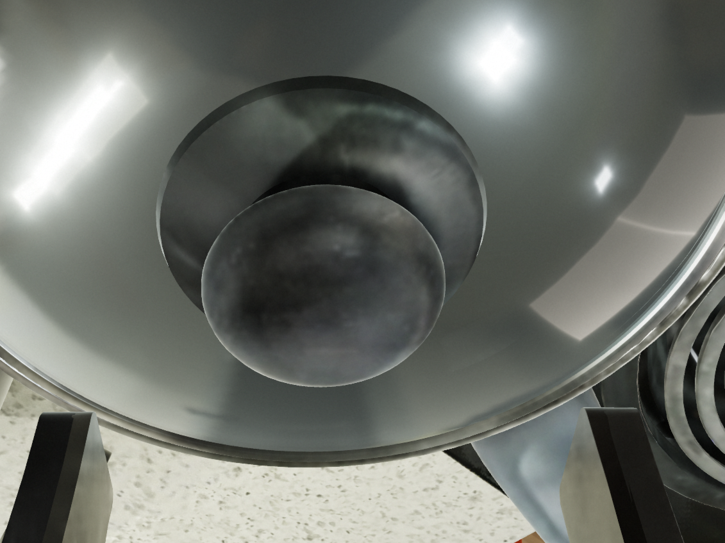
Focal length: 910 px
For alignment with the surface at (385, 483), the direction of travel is right.
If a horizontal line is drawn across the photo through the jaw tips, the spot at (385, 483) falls below it.
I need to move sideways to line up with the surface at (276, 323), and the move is 1 centimetre to the left.
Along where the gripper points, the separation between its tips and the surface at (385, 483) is 21 centimetres.
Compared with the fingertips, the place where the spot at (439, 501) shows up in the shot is lower.
